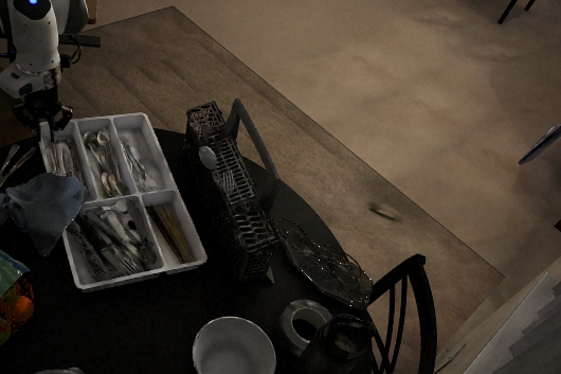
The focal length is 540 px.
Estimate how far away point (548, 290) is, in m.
1.204
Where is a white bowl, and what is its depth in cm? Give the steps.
Position in the image: (233, 341)
Edges: (192, 357), (276, 357)
Span in pixels = 276 − 192 = 84 px
Actual span ≈ 16.2 cm
Distance from the camera = focal length × actual span ÷ span in pixels = 540 × 16.2 ÷ 84 = 104.1 cm
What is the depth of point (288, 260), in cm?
129.4
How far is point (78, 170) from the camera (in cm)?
133.0
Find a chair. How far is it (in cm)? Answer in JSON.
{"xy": [430, 341], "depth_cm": 109.8}
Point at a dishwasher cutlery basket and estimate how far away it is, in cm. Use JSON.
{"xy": [209, 187], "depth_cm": 128.0}
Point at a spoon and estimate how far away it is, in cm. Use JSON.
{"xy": [108, 184], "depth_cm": 130.5}
